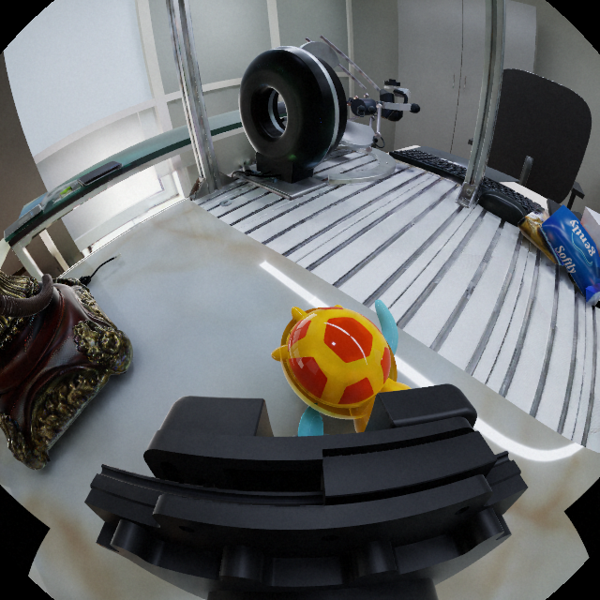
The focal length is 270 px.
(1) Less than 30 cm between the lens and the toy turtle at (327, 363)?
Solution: yes
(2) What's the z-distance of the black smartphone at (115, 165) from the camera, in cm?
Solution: Roughly 81.2 cm from the viewpoint.
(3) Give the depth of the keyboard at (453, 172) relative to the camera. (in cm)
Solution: 46.2 cm, roughly.
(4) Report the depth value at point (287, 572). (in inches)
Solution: That's 1.0 in.
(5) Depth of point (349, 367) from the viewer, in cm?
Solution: Close to 13.1 cm.
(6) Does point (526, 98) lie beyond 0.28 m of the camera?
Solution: yes
